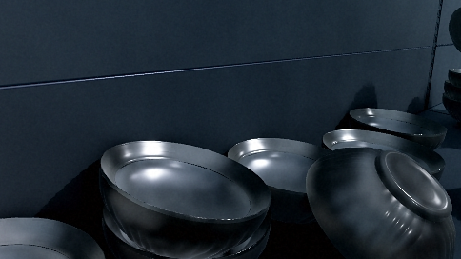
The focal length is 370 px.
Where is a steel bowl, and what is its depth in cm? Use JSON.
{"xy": [167, 187], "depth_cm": 28.3}
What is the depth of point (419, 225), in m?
0.241
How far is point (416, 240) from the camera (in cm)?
23.8
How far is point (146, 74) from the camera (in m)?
0.287
